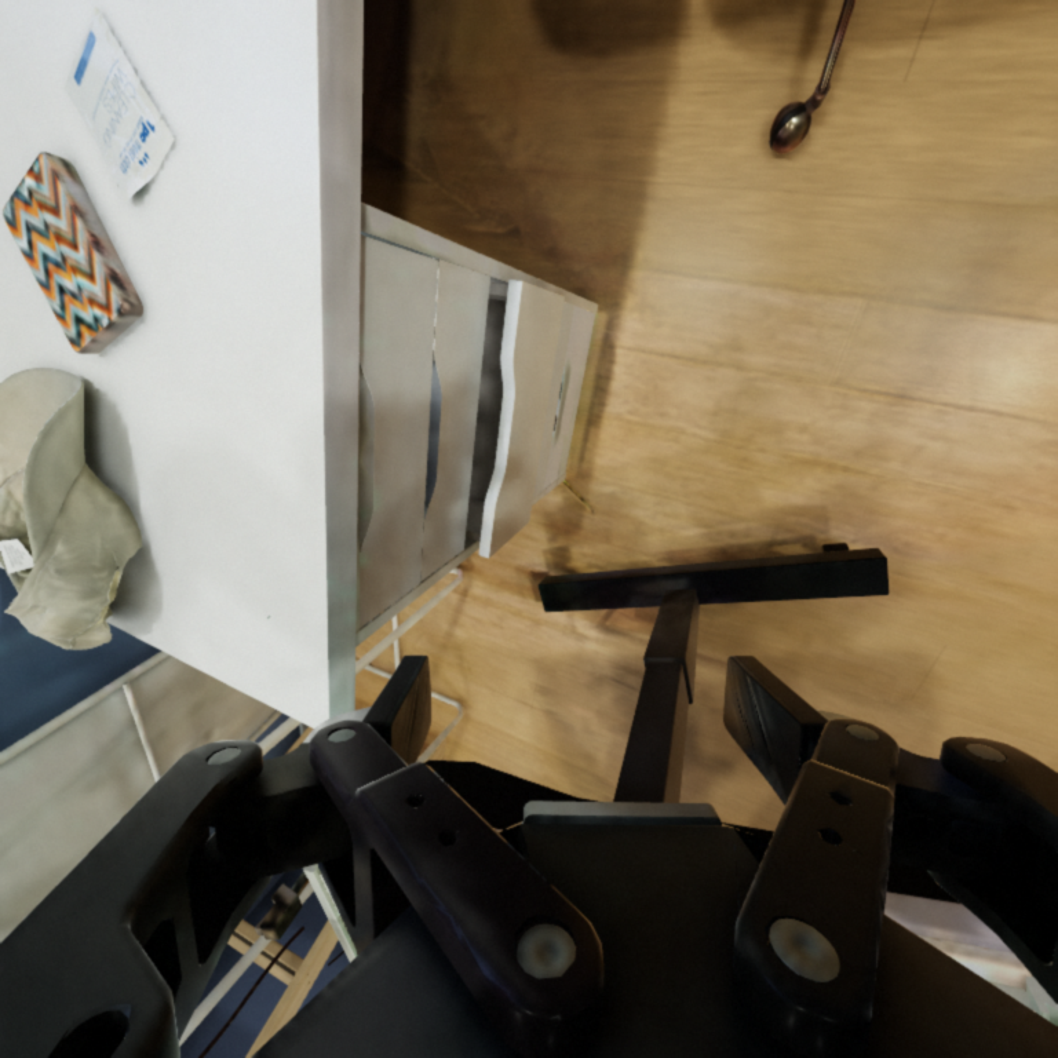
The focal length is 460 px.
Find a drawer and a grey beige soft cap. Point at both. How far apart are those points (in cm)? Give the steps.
Drawer: pixel (564, 409), depth ~ 88.1 cm
Grey beige soft cap: pixel (51, 573), depth ~ 36.3 cm
Gap across the image ~ 51.4 cm
Depth gap = 88.1 - 36.3 = 51.8 cm
Straight-line distance = sqrt(gap across the image**2 + depth gap**2) = sqrt(51.4**2 + 51.8**2) = 73.0 cm
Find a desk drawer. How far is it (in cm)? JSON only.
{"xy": [460, 305], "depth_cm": 45.0}
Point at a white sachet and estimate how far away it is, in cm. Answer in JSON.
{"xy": [117, 104], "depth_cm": 28.0}
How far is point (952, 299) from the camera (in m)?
0.72
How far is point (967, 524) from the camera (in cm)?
80.8
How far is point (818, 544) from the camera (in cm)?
90.6
